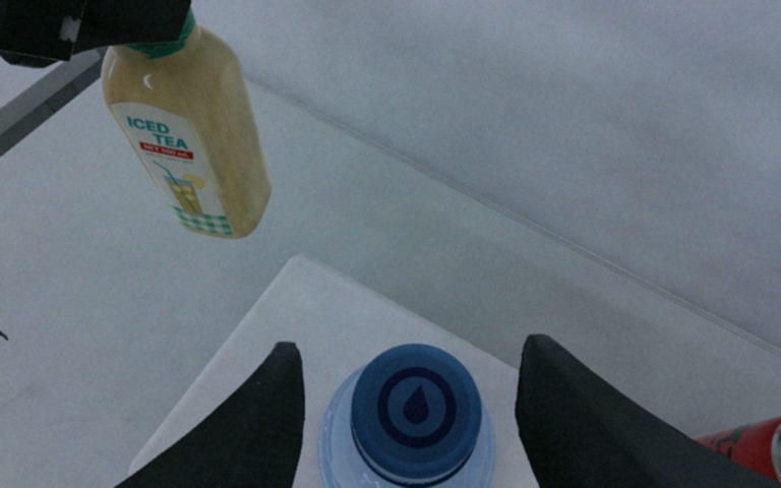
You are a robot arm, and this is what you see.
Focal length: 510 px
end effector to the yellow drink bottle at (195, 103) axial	16.3 centimetres
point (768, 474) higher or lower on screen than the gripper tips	Lower
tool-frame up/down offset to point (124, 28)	Up 7.6 centimetres
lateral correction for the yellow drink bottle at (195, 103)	Left
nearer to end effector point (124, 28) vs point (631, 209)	Point (124, 28)
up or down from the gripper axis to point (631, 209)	Down
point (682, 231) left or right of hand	Right
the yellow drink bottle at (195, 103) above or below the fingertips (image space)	Above
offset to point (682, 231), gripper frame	Right 22.3 centimetres, down 6.8 centimetres, forward 27.1 centimetres
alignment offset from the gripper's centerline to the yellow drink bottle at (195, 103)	Left 10.0 centimetres, up 4.2 centimetres
